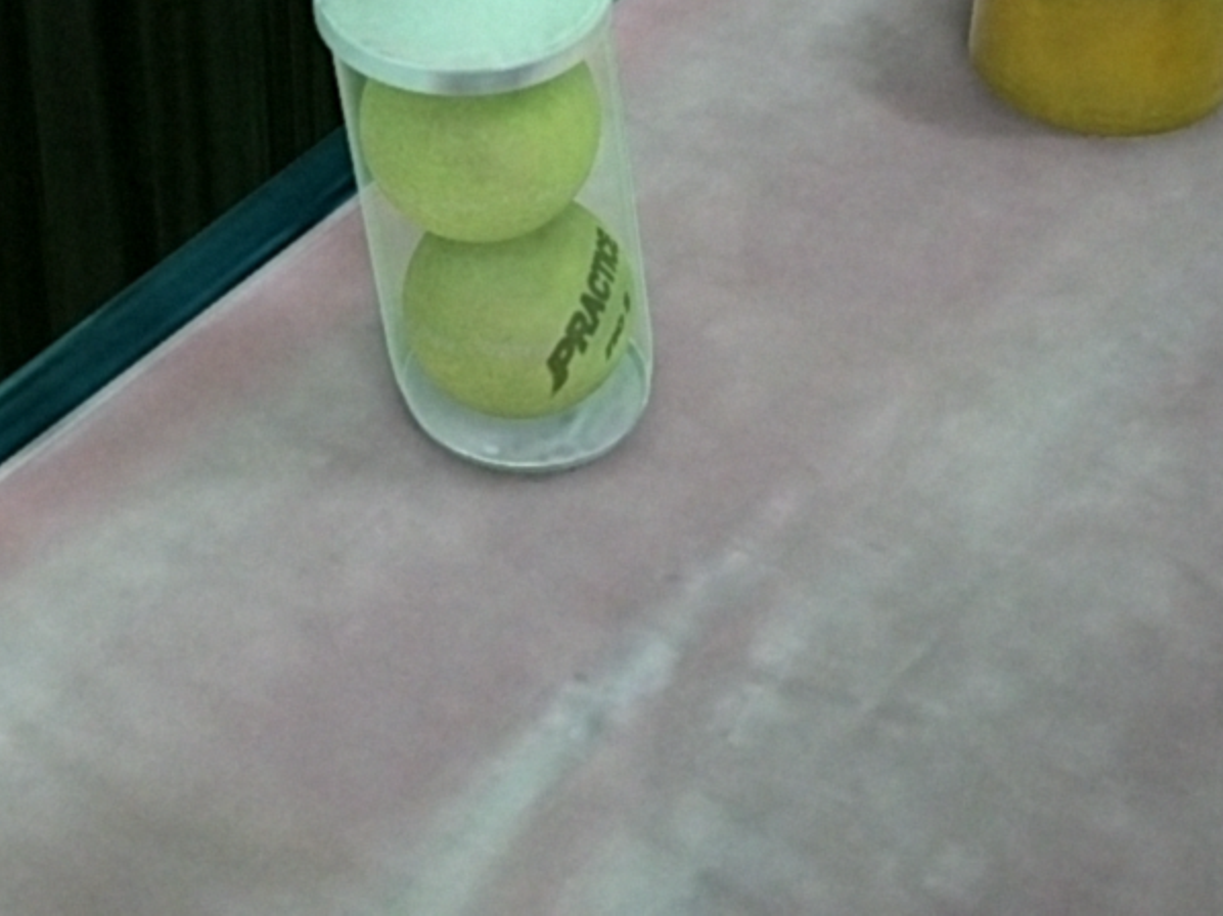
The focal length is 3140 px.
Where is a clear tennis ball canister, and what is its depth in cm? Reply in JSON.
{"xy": [500, 242], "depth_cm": 82.6}
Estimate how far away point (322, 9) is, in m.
0.818
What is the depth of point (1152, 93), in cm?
96.9
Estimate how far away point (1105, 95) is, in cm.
97.1
